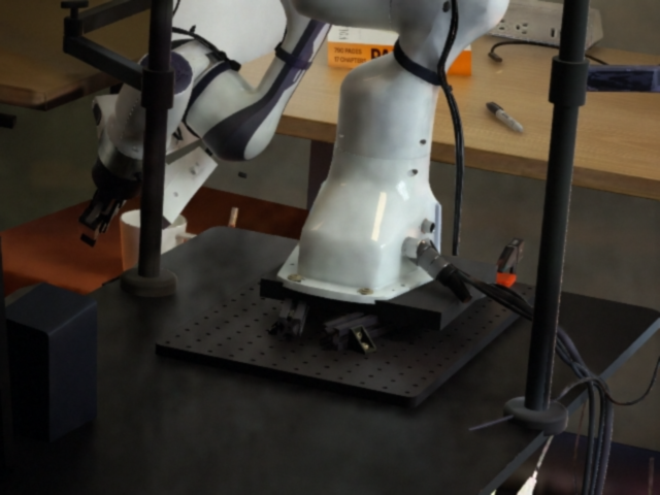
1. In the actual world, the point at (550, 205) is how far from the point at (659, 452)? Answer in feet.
Approx. 5.9 feet.
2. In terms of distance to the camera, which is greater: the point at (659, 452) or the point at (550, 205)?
The point at (659, 452).
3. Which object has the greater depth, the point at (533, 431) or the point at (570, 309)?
The point at (570, 309).
